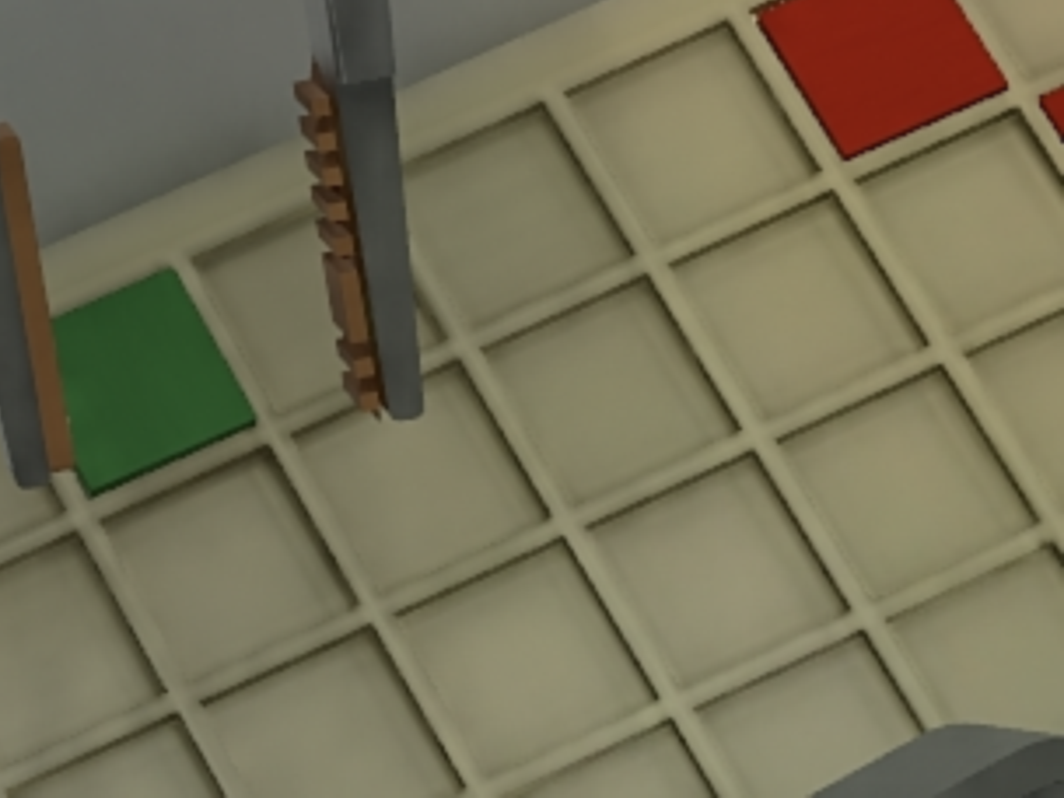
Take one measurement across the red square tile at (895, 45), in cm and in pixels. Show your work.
Physical span ~ 2.5 cm
Opposite edges: (798, 89), (965, 15)
Span in pixels = sqrt((965 - 798)**2 + (89 - 15)**2) = 183 px
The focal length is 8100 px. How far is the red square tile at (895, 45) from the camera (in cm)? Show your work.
Depth = focal length * physical span / span in pixels = 8100 * 2.5 / 183 = 110.7 cm
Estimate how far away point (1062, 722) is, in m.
1.05
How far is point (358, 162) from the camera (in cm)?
90.9
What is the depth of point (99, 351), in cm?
107.3
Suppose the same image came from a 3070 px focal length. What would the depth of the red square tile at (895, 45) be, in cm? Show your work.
Depth = focal length * physical span / span in pixels = 3070 * 2.5 / 183 = 41.9 cm
